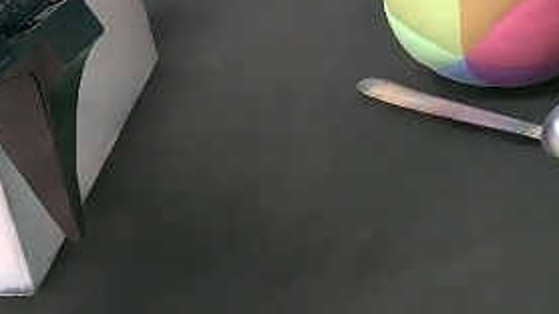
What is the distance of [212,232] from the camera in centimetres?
103.2

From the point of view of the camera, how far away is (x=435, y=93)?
3.594 feet

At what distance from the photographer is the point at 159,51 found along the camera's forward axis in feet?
3.898

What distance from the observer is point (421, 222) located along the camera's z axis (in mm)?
1005

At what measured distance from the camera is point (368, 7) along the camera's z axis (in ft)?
3.878

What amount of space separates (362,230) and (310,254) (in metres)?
0.026

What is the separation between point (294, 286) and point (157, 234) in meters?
0.085

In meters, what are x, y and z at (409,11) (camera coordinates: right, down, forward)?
(0.057, -0.064, 1.048)

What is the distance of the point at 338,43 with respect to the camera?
115.6 cm

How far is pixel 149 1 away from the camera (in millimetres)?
1239

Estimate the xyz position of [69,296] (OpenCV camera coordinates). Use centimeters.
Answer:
(-9.0, 6.0, 101.2)

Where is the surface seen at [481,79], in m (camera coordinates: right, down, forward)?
(0.090, -0.035, 1.062)

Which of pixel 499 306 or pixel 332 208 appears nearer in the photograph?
pixel 499 306

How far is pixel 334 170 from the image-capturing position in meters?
1.056

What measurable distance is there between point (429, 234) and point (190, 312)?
10.6 cm

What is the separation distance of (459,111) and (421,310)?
5.48 inches

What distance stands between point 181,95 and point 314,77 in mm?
66

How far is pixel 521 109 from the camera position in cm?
106.7

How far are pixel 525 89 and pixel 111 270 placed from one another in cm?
21.0
